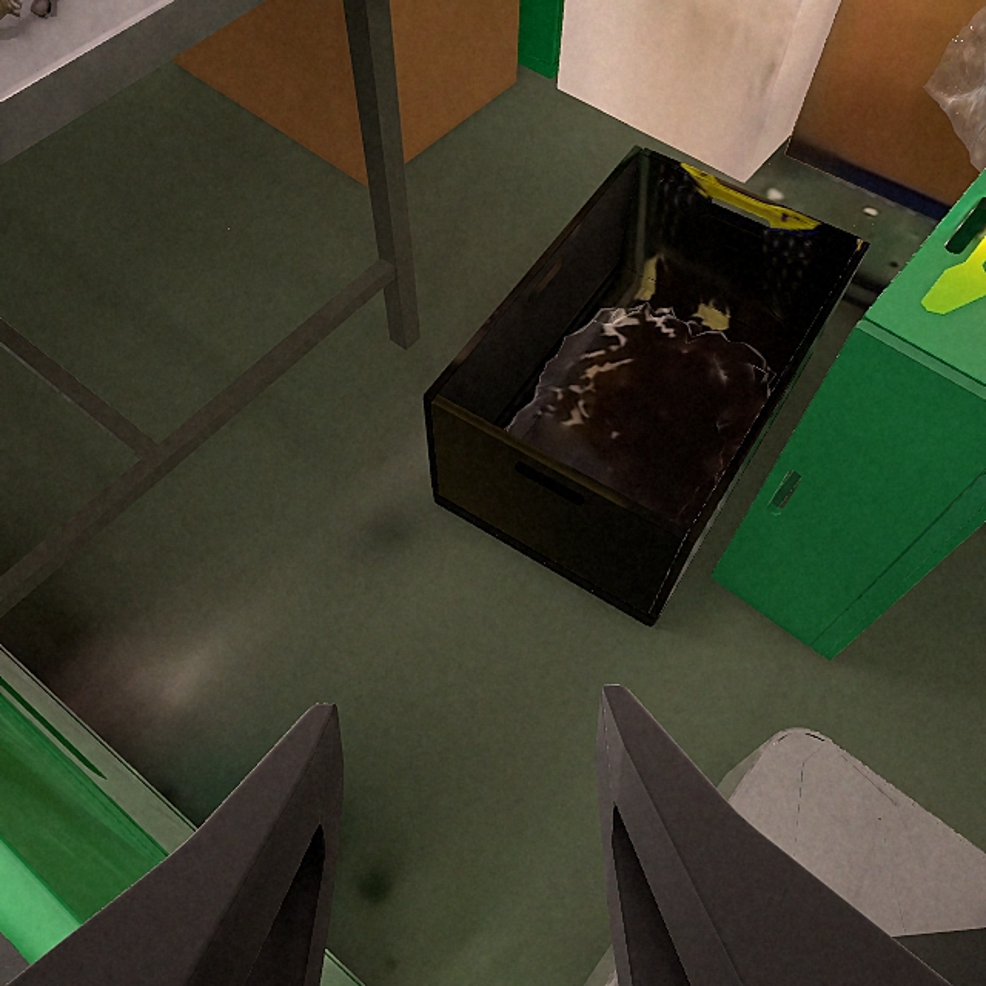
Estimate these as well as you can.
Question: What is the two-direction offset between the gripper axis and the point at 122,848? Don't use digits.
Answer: Left by six inches / down by eight inches.

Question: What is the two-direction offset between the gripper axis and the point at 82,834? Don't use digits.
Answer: Left by six inches / down by seven inches.

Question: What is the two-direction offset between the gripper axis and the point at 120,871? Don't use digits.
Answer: Left by five inches / down by seven inches.

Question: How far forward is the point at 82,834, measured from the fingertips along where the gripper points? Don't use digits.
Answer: Five inches.

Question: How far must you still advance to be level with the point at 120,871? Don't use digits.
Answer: Four inches.

